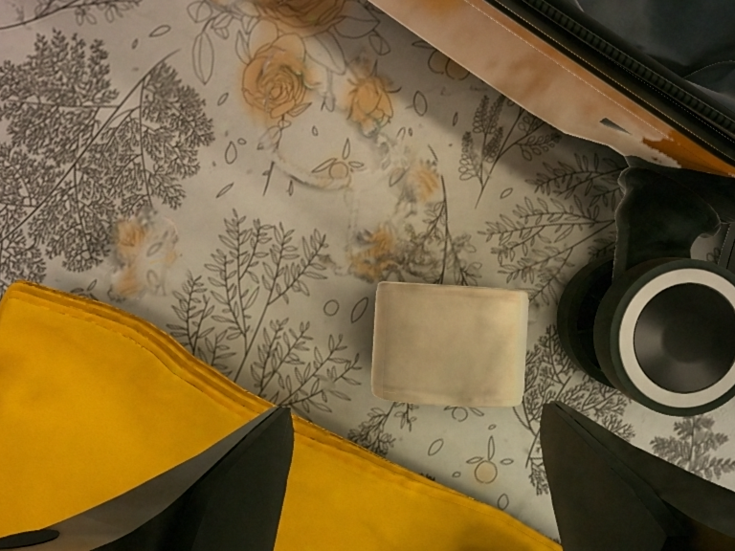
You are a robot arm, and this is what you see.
- What depth would a depth sensor at the camera report for the spot at <312, 221>? Answer in mm.
= 254
- What depth would a depth sensor at the camera report for the spot at <621, 143>? Answer in mm.
= 209
- What depth would a depth sensor at the camera report for the spot at <729, 88>? Answer in mm.
= 181
- What depth would a depth sensor at the camera report for the spot at <695, 74>? Answer in mm.
= 208
- What depth would a depth sensor at the camera report for the spot at <715, 372>? Answer in mm.
= 193
- What depth would a depth sensor at the camera report for the spot at <172, 341>? Answer in mm.
= 222
- Measure how far the spot at <323, 466> and the spot at <715, 372> are from each other. Answer in mm.
= 139
- In this picture, how far from the camera is the spot at <323, 466>? Answer in mm.
= 230
